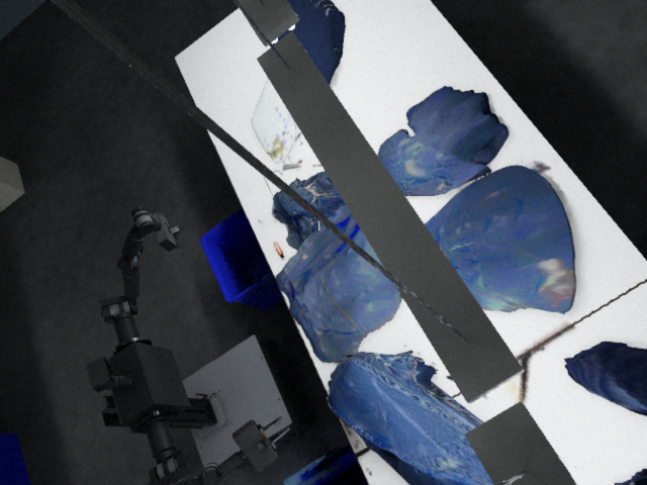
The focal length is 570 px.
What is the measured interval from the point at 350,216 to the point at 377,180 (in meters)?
1.065

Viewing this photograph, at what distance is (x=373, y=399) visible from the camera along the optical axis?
211.4cm

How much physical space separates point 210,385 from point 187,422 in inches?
14.59

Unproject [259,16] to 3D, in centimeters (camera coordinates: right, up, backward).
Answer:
(-20.7, 72.9, -184.4)

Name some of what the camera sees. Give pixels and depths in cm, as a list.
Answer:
- folded denim garment [430,430]: 203.0 cm

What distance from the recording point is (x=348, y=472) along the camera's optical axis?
9.603 feet

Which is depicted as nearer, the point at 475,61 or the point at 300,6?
the point at 475,61

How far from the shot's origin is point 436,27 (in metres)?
2.700

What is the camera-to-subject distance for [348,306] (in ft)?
7.945

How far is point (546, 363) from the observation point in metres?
2.072

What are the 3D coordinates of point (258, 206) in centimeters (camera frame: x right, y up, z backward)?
(-31.9, 17.6, -279.8)

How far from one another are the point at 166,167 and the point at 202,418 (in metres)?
2.040

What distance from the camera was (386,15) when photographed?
2838mm

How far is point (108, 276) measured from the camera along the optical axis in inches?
165.58

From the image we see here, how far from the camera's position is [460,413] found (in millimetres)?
2027

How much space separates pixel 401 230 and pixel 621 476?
3.973 ft

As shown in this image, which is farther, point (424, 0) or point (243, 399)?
point (243, 399)

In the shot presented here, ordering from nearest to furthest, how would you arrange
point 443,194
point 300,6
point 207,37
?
1. point 443,194
2. point 300,6
3. point 207,37
